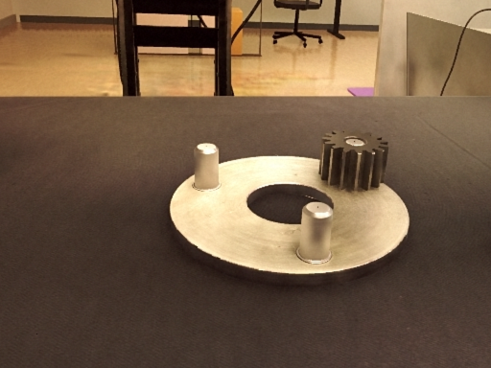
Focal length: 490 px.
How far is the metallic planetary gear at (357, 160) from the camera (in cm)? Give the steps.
Physical size ≈ 4.2 cm
Edge pixels: (320, 157), (386, 163)
Apparent size = √((386 − 320)² + (163 − 157)²) = 66 px
Distance = focal length × physical size / apparent size = 490 × 4.2 / 66 = 31.2 cm
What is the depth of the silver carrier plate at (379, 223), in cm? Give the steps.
Physical size ≈ 13.1 cm
Edge pixels: (169, 204), (406, 238)
Apparent size = √((406 − 169)² + (238 − 204)²) = 239 px
Distance = focal length × physical size / apparent size = 490 × 13.1 / 239 = 26.9 cm
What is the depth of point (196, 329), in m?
0.200
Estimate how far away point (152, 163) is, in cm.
34.9
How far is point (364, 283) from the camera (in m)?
0.234
